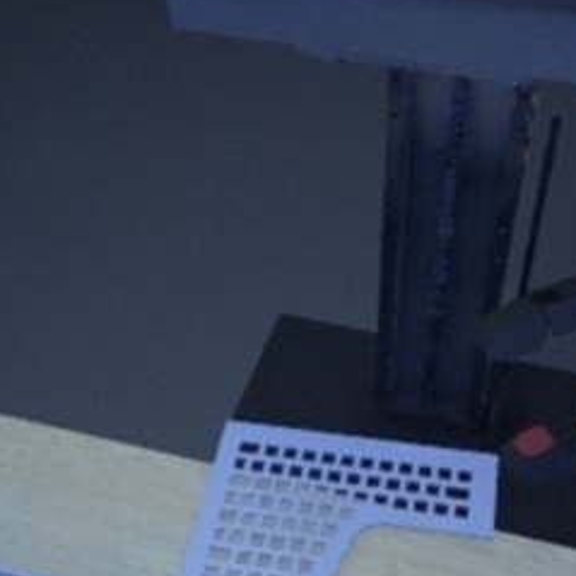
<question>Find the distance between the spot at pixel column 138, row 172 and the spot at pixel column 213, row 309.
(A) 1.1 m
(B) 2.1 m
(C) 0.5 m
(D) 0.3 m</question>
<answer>(C) 0.5 m</answer>
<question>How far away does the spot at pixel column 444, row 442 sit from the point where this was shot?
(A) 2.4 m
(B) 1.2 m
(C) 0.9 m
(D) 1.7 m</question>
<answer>(B) 1.2 m</answer>
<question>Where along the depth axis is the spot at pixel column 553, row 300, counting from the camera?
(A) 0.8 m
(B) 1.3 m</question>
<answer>(A) 0.8 m</answer>
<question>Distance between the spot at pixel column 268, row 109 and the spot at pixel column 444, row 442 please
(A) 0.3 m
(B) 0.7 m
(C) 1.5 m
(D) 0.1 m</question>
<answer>(C) 1.5 m</answer>
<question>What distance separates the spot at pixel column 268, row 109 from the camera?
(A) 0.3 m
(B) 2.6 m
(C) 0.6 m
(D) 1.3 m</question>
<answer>(B) 2.6 m</answer>
